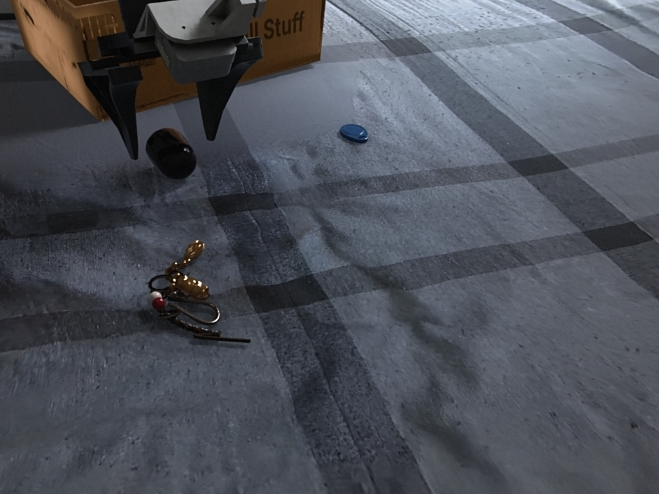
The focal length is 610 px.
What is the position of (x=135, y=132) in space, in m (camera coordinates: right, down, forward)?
(-0.157, -0.093, 0.492)

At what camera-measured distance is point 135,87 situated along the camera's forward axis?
443 millimetres

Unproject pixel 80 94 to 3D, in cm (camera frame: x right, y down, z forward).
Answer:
(-25.8, -15.8, 62.9)

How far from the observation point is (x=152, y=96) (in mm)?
638

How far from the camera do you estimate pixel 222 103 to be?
0.519 meters

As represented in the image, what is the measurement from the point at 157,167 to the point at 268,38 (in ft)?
0.828

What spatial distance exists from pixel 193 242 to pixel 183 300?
0.060m

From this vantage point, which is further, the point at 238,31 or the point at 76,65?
the point at 76,65

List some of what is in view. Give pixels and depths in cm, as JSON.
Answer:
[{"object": "blue key fob tag", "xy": [361, 135], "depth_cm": 63.3}, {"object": "black round cap", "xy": [170, 154], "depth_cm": 52.0}]

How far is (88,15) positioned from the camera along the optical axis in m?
0.555

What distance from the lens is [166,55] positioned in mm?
393

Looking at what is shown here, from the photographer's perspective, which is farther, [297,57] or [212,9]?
[297,57]

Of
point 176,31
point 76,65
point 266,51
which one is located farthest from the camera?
point 266,51

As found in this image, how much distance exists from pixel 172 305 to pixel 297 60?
432mm

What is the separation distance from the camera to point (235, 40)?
0.407 meters

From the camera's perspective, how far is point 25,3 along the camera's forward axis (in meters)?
0.655

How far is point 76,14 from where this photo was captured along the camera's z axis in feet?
1.797

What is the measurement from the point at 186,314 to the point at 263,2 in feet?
0.685
